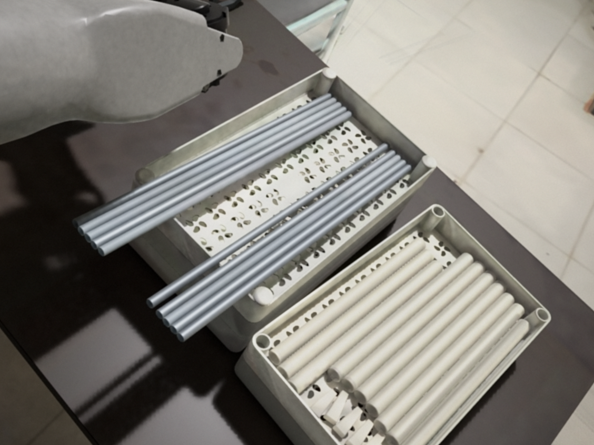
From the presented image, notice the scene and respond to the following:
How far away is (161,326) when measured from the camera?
2.179ft

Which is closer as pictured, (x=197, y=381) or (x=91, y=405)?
(x=91, y=405)

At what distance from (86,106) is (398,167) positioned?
41.6cm

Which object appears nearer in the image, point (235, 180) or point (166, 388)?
point (166, 388)

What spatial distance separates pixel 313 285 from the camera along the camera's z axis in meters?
0.723

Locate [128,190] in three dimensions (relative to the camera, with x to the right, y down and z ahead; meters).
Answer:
(-0.189, -0.036, 0.744)

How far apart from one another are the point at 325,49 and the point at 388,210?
128.1cm

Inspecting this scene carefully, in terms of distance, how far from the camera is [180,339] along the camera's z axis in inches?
21.34

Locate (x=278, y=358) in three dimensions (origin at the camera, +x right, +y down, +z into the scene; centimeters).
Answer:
(-1.8, 13.2, 64.1)

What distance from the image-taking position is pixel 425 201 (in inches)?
35.03

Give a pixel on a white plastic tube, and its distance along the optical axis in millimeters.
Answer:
(472, 310), 737 millimeters

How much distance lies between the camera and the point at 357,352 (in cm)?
65.8

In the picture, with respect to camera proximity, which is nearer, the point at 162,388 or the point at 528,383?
the point at 162,388

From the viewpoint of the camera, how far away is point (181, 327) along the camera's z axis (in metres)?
0.542

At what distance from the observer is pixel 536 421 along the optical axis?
0.746 m

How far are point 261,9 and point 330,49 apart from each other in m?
0.959

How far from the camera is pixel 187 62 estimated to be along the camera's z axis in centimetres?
54.0

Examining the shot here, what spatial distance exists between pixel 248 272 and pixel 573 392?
440 millimetres
